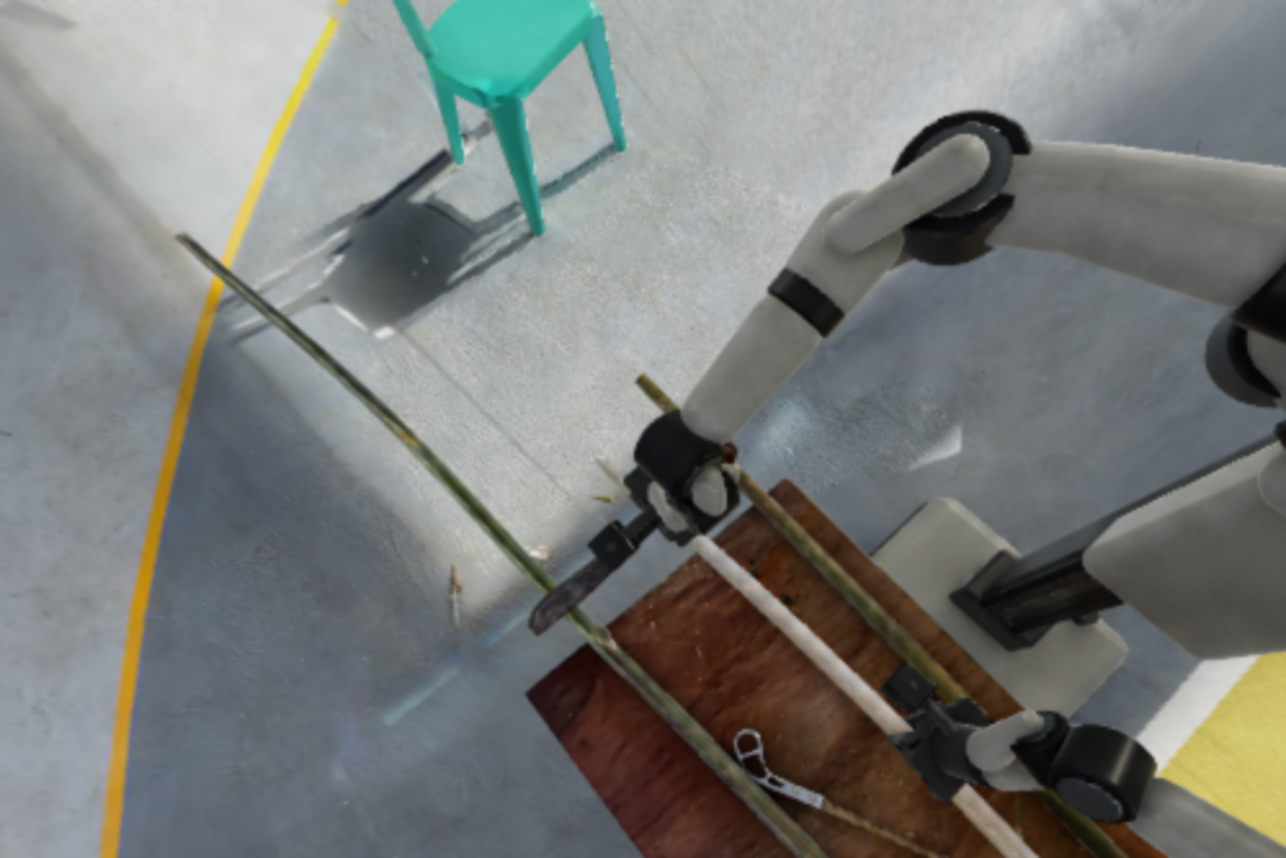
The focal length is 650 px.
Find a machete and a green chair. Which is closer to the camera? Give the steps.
Machete: pixel (550, 606), depth ≈ 86.5 cm
Green chair: pixel (483, 52), depth ≈ 170.6 cm
Depths: 86.5 < 170.6
Answer: machete
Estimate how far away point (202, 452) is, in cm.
193.9
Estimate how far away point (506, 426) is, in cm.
183.6
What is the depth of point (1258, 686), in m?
1.412
